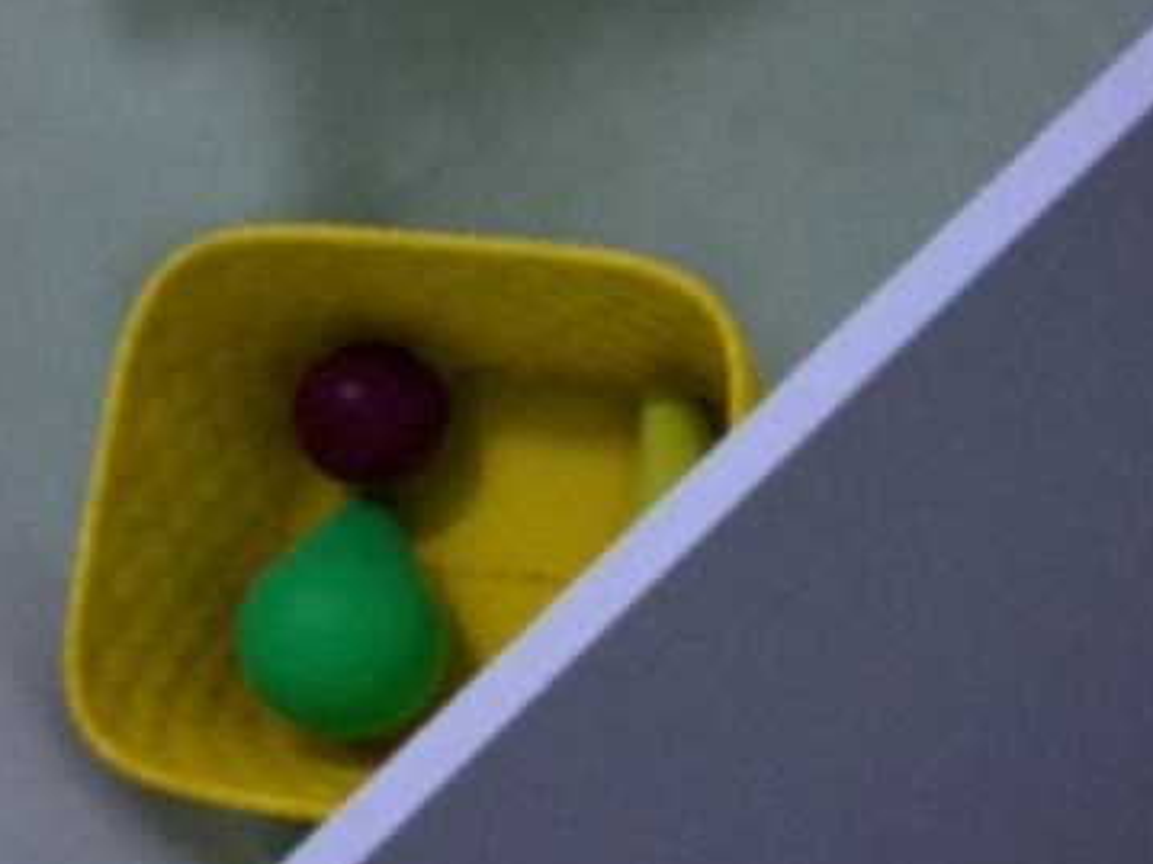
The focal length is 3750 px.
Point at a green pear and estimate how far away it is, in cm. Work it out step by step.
Position in the image: (348, 627)
Edges: (291, 546), (392, 725)
Span in pixels = sqrt((392 - 291)**2 + (725 - 546)**2) = 206 px
Physical span ~ 6.7 cm
Distance = focal length * physical span / span in pixels = 3750 * 6.7 / 206 = 122.0 cm
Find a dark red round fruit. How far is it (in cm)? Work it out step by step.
Position in the image: (380, 435)
Edges: (293, 415), (452, 415)
Span in pixels = 452 - 293 = 159 px
Physical span ~ 5.2 cm
Distance = focal length * physical span / span in pixels = 3750 * 5.2 / 159 = 122.6 cm
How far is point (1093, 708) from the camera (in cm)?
70.3
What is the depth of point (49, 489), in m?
1.321
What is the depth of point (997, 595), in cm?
62.4
